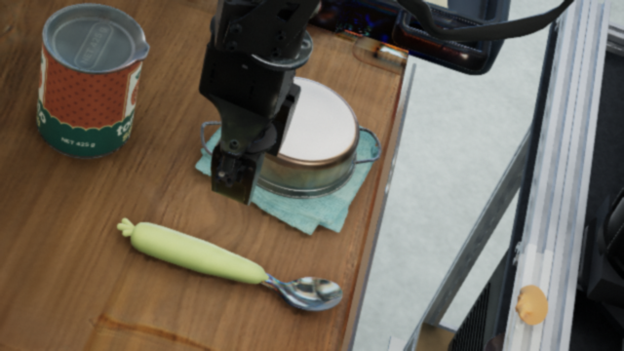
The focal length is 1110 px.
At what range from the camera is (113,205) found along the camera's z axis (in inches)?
29.16

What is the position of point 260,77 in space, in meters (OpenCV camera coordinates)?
(-0.028, -0.054, 0.607)

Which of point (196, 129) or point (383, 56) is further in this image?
point (383, 56)

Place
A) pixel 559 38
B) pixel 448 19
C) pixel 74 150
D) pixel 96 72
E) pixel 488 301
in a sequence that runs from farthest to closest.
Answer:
pixel 488 301 > pixel 559 38 > pixel 448 19 > pixel 74 150 > pixel 96 72

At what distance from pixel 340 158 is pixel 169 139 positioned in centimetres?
12.5

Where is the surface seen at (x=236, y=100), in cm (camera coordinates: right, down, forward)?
(-4.3, -4.2, 62.6)

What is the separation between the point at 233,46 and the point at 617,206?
343 millimetres

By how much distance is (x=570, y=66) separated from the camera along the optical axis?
0.96m

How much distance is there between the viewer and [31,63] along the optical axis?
0.81 metres

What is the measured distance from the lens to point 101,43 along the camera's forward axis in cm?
72.9

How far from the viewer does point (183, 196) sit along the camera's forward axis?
76.0 centimetres

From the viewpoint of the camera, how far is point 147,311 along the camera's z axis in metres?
0.69

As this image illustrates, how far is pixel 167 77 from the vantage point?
83.1cm

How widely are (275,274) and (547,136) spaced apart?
278mm

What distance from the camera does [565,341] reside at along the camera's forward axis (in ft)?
2.47

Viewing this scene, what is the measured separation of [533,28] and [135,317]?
0.30m
